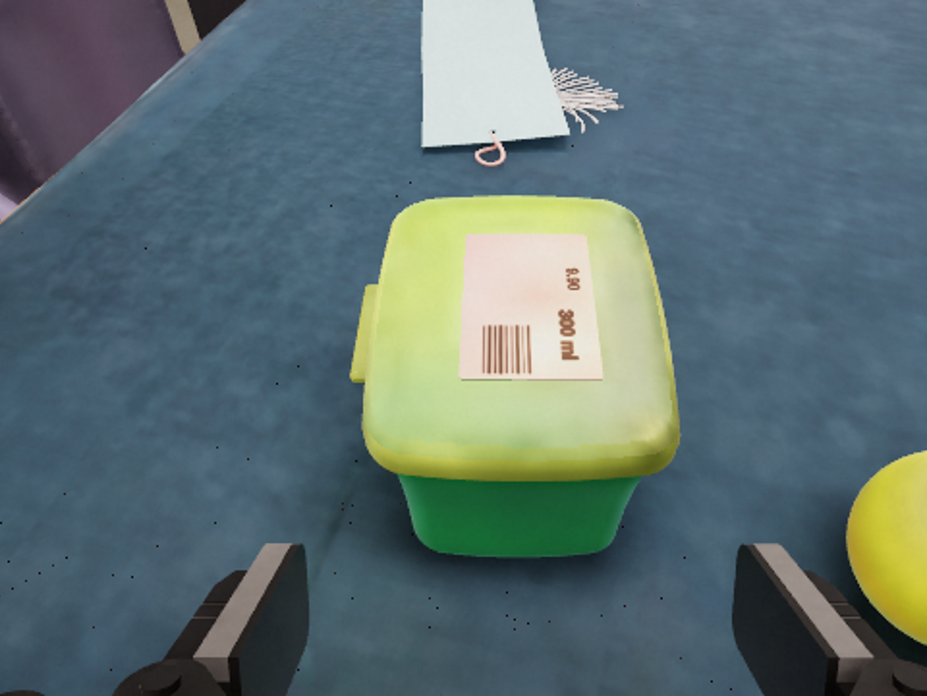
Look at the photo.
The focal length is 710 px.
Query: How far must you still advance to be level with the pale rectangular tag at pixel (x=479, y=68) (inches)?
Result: 10.7
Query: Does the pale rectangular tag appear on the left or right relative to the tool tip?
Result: left
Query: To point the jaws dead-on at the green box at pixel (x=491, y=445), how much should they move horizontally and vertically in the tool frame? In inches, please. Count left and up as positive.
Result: (0.2, 1.0)
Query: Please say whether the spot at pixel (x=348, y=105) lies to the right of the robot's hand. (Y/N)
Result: N.
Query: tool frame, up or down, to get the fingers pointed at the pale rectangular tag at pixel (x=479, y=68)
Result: up
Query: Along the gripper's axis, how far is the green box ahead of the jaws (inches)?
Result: 0.3
